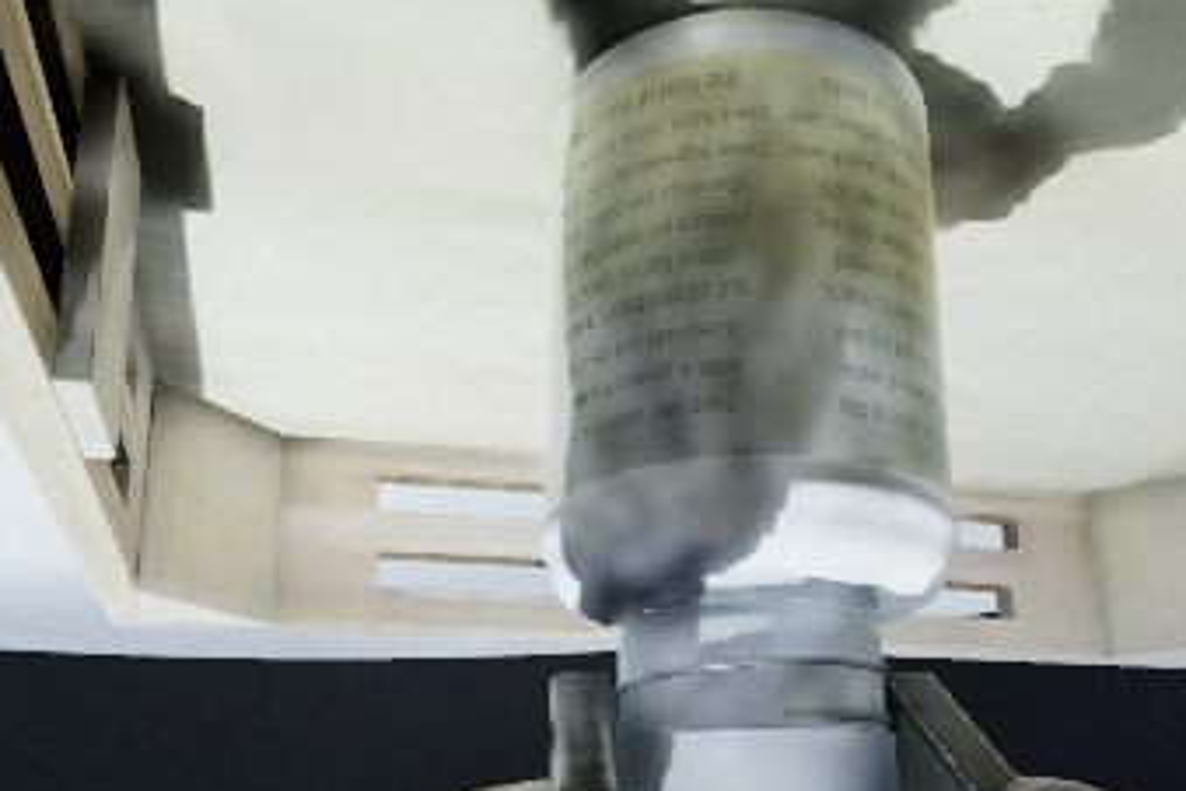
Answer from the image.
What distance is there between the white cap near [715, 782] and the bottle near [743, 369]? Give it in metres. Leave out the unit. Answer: 0.049
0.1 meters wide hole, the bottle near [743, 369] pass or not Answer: yes
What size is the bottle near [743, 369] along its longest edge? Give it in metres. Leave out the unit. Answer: 0.091
